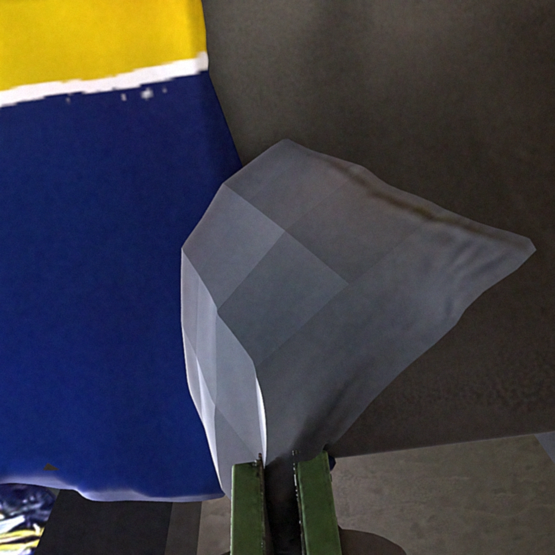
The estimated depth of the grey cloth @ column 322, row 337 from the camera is 189 millimetres.
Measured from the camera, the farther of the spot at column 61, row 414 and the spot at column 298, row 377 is the spot at column 61, row 414.
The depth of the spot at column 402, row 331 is 171 millimetres.
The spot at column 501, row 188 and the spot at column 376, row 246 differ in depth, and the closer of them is the spot at column 376, row 246.
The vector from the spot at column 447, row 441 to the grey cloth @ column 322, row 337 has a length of 263 millimetres.
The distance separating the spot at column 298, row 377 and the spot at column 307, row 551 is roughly 60 millimetres.
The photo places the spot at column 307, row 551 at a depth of 124 millimetres.
